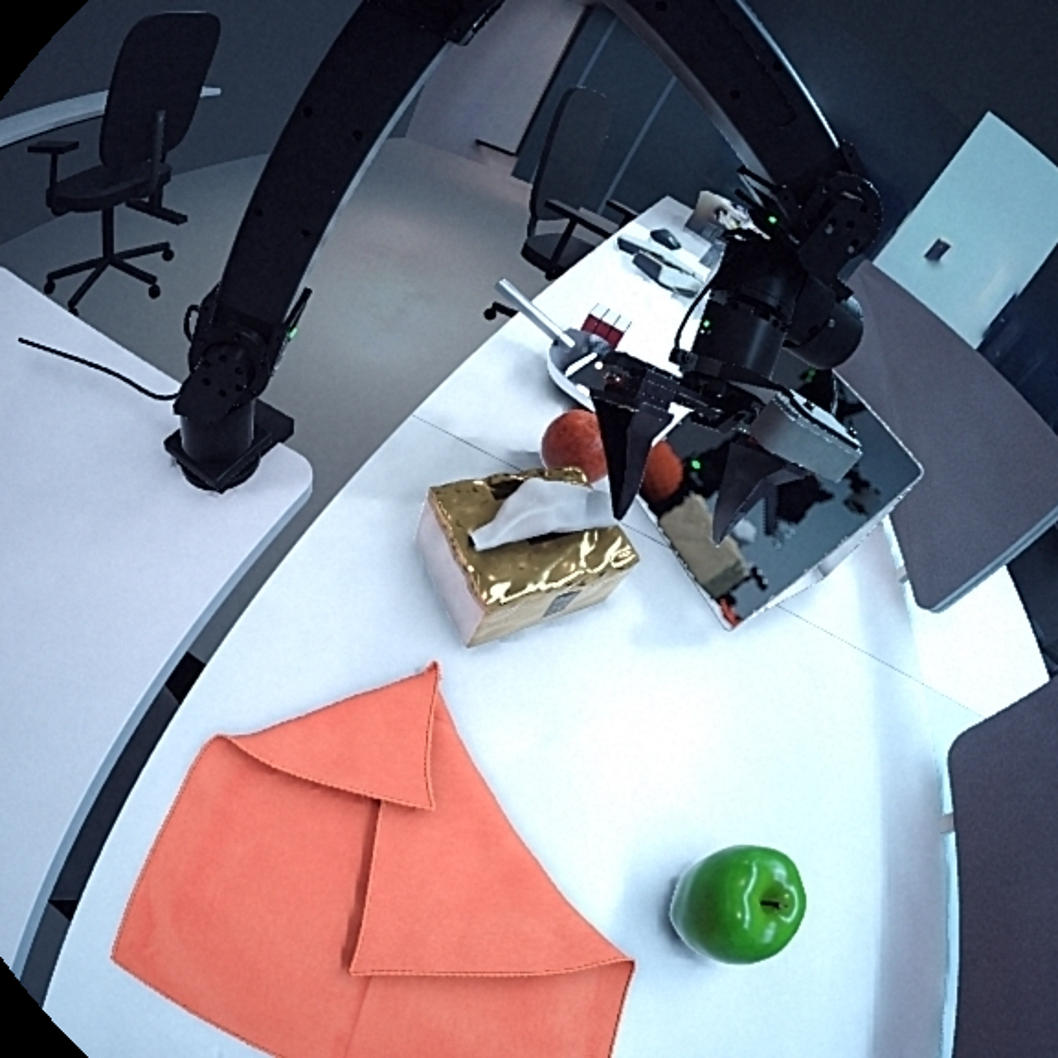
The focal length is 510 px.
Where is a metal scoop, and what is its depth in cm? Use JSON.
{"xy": [568, 357], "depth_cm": 60.4}
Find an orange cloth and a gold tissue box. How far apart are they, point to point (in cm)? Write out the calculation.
Orange cloth: pixel (388, 825), depth ≈ 22.6 cm
Gold tissue box: pixel (491, 528), depth ≈ 31.0 cm
Difference across the image ≈ 16.9 cm
Depth difference = 31.0 − 22.6 = 8.4 cm
Distance = √(difference across the image² + depth difference²) = √(16.9² + 8.4²) = 18.9 cm
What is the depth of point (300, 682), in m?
0.26
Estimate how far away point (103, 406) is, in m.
0.29
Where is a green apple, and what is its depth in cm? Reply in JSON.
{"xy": [715, 893], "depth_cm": 22.5}
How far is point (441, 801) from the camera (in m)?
0.25
